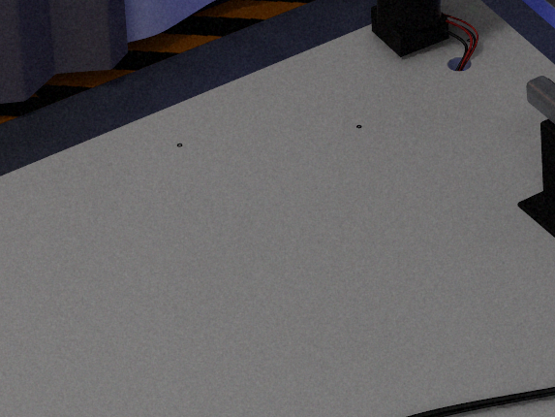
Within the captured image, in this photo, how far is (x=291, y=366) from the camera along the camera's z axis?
4.408 m

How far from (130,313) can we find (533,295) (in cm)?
35.8

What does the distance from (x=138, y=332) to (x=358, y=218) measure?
0.245m

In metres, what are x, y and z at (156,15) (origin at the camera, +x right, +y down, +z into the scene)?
(-0.144, -0.231, 6.016)

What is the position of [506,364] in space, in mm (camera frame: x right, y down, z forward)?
(199, 136, 4390)

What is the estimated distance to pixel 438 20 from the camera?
15.588 ft

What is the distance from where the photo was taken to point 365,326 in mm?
4444

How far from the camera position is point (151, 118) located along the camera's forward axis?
4705 millimetres

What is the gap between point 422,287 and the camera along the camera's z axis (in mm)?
4482

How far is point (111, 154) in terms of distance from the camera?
466.5 centimetres

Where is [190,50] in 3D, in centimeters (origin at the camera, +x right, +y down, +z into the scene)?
(-10.5, -18.9, 606.2)

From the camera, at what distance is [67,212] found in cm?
460.1

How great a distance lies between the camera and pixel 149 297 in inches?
177.02

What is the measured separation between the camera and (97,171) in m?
4.647
